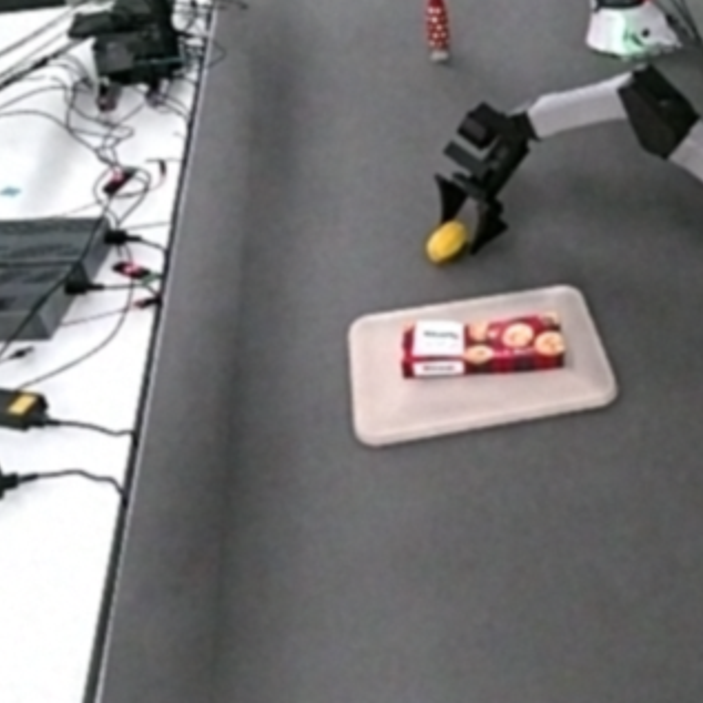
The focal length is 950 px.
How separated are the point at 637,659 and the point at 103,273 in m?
1.124

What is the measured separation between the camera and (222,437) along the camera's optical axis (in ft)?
4.691

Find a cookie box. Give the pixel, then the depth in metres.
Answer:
(526,333), 1.400 metres

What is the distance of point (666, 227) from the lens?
1635 mm

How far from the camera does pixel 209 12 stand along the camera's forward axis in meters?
2.669

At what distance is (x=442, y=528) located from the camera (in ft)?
4.109

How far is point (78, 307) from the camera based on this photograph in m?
1.722

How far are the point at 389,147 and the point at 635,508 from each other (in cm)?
101.1

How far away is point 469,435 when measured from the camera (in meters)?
1.356

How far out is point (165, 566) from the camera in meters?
1.287

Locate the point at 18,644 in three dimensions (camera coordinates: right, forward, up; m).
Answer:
(-0.357, 1.262, -0.314)

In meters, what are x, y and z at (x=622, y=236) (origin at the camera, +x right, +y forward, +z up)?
(0.477, 1.634, 0.200)

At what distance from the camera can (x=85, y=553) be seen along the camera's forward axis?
134.0 centimetres
